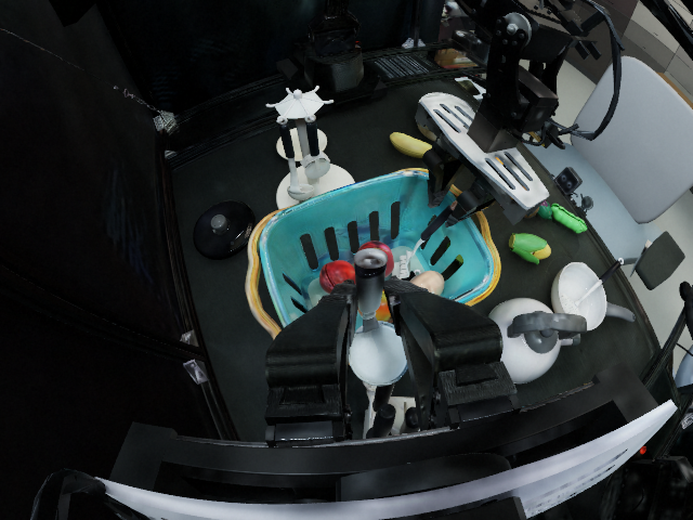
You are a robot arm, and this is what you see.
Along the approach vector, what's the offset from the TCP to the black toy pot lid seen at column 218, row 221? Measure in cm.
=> ~29.9 centimetres.
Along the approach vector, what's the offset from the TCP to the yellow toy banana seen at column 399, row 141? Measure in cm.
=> ~43.2 centimetres.
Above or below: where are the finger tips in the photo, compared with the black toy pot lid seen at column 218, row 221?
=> Below.
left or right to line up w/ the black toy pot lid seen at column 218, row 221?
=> Left.
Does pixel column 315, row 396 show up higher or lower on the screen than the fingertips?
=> Lower.
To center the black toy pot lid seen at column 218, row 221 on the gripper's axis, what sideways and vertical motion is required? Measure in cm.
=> Left: 21.1 centimetres, down: 7.7 centimetres.
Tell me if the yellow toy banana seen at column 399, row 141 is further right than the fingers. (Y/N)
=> Y.
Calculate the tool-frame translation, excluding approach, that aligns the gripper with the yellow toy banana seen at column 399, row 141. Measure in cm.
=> Right: 9.8 centimetres, up: 2.7 centimetres.
